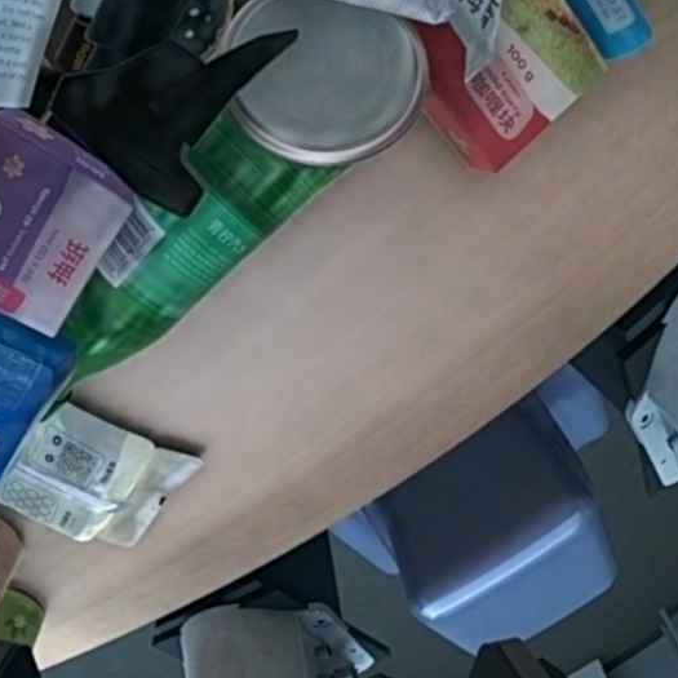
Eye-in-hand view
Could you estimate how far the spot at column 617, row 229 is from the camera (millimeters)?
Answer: 268mm
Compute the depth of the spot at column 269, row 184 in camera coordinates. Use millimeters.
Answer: 171mm
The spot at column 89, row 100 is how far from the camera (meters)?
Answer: 0.124m
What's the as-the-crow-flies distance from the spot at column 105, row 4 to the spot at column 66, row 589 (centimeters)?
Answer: 44.6cm
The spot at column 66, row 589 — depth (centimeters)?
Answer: 32.7cm
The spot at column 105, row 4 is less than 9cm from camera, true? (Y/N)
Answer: N
